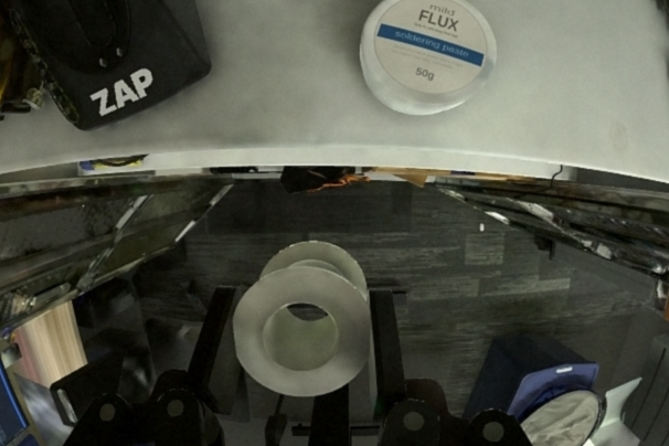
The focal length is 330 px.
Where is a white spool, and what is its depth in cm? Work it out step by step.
Location: (297, 352)
Edges: (232, 318), (369, 318)
Size in the image = 369 − 232 = 137 px
Physical size ≈ 4.0 cm
Distance = focal length × physical size / size in the image = 330 × 4.0 / 137 = 9.6 cm
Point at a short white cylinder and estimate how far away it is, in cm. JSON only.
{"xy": [456, 52], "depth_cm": 11.7}
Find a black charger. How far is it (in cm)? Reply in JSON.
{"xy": [78, 32], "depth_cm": 10.6}
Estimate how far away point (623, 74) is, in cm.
14.3
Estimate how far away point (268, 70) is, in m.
0.147
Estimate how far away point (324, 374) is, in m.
0.096
